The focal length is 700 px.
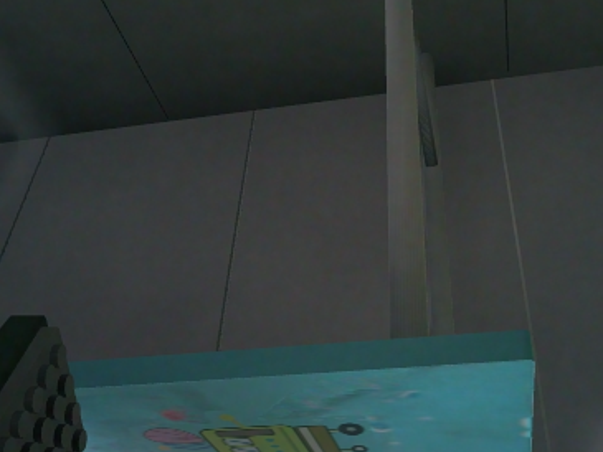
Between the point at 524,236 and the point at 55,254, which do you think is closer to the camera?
the point at 524,236

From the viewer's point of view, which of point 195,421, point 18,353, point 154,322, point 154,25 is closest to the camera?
point 18,353

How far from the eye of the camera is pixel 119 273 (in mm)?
1084

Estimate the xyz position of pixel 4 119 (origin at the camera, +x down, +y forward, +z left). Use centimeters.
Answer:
(-19.4, 130.6, 53.7)

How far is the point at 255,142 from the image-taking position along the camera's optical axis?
1.190m

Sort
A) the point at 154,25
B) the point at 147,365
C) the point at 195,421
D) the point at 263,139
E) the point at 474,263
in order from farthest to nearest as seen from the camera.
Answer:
1. the point at 263,139
2. the point at 154,25
3. the point at 474,263
4. the point at 195,421
5. the point at 147,365

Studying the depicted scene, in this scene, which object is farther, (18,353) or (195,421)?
(195,421)

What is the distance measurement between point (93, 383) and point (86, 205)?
2.694 feet

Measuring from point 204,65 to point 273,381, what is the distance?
2.828 feet

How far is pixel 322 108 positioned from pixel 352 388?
857 millimetres

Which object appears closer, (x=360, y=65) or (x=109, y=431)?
(x=109, y=431)

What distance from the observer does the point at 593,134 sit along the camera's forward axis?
1022mm

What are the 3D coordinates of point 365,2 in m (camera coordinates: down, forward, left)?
(-0.338, 1.048, -0.098)

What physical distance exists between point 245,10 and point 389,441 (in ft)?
2.596

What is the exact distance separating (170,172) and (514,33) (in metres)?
0.604

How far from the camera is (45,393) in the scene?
93mm

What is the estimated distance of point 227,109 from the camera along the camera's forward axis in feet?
4.086

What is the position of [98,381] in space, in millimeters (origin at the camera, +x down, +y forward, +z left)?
(91, 418, 118)

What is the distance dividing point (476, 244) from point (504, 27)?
0.359 meters

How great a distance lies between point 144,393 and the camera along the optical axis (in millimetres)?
419

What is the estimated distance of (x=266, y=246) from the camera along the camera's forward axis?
1.045 m

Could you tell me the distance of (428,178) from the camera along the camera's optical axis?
0.951 metres

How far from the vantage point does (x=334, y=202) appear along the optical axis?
1.066 meters
